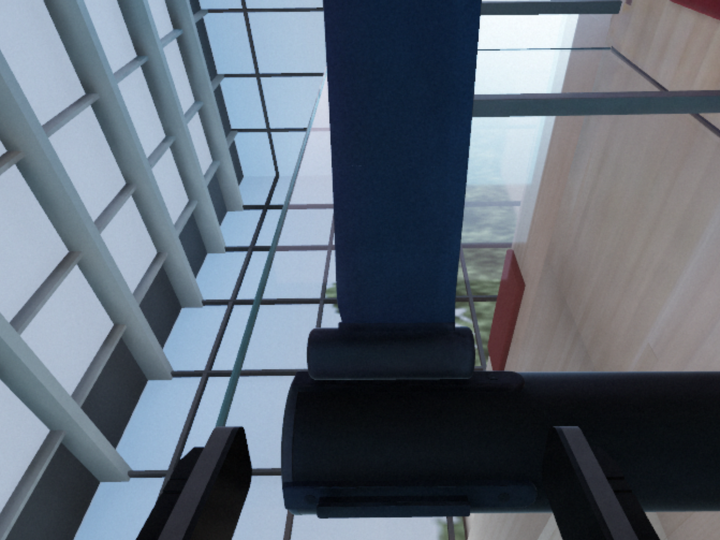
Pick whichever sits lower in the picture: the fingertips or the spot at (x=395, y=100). the fingertips
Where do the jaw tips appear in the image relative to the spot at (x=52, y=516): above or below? above
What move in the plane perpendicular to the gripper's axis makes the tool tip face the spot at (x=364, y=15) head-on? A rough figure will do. left by 1 centimetre, up by 11 centimetres
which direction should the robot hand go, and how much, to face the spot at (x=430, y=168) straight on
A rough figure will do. right by 1 centimetre, up by 7 centimetres
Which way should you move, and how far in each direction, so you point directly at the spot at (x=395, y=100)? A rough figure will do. left by 0 centimetres, up by 9 centimetres
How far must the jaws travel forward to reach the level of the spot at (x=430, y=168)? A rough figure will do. 6 centimetres
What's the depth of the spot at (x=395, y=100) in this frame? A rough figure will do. 15 centimetres
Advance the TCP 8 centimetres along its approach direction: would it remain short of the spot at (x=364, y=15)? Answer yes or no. no
